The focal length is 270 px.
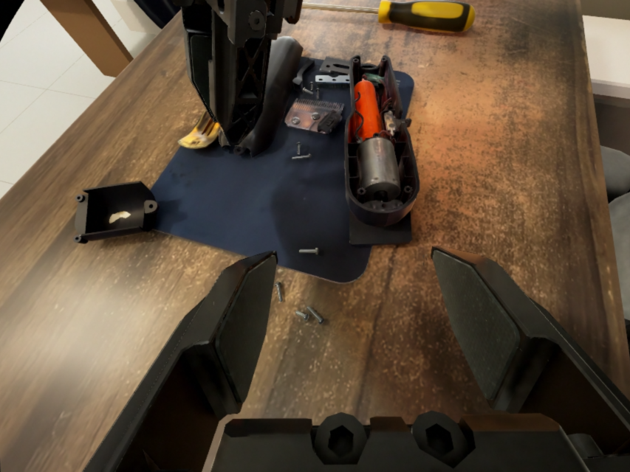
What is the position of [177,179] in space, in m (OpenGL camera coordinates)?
(-0.111, 0.047, -0.228)

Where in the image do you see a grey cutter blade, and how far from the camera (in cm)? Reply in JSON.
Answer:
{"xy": [341, 63], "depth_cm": 26.6}

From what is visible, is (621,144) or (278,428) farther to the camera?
(621,144)

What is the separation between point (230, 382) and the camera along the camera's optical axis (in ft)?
0.220

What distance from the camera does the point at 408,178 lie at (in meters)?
0.175

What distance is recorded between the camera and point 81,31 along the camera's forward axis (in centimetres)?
136.9

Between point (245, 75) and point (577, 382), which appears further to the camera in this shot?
point (245, 75)

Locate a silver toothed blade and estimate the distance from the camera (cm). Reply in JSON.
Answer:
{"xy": [307, 108], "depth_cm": 24.3}

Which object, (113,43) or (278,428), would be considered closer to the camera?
(278,428)

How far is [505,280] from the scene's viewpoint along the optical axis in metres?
0.065

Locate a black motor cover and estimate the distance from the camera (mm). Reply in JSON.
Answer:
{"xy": [115, 200], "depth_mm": 215}

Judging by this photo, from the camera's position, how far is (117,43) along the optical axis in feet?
4.494

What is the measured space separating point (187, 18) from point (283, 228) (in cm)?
12.8

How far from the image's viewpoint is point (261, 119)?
0.726 feet

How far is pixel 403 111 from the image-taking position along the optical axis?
234 millimetres

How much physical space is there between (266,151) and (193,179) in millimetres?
63

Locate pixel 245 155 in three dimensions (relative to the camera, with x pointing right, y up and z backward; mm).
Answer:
(-57, 69, -231)

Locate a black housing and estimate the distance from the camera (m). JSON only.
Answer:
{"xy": [377, 205], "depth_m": 0.165}

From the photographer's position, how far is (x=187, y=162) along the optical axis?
0.769ft

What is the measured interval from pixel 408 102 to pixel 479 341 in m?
0.231
